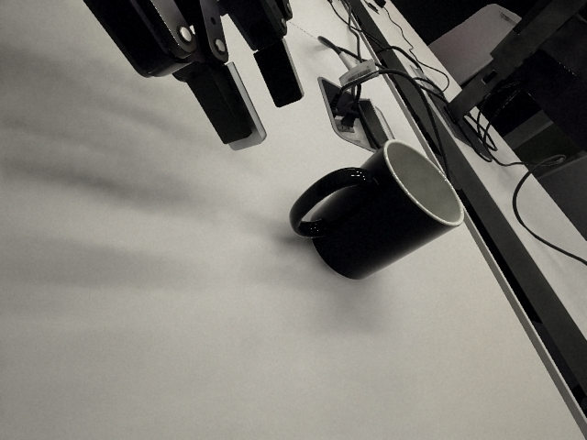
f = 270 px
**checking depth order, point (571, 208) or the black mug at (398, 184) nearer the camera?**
The black mug at (398, 184).

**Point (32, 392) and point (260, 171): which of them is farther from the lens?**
Point (260, 171).

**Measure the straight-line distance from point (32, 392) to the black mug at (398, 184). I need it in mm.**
212 millimeters.

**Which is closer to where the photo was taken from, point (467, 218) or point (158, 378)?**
Point (158, 378).

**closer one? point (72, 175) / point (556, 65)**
Point (72, 175).

